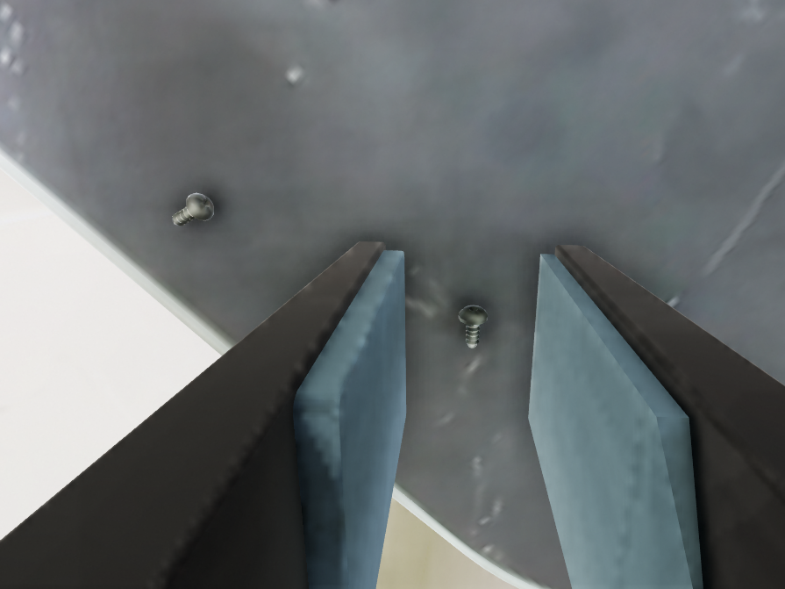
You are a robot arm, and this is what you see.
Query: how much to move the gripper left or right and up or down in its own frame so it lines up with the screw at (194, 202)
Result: left by 4.8 cm, then up by 1.9 cm
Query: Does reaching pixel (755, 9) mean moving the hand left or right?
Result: right
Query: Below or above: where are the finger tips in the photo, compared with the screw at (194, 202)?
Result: below
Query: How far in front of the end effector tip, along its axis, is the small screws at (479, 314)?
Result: 1.2 cm
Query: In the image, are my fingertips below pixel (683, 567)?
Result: no
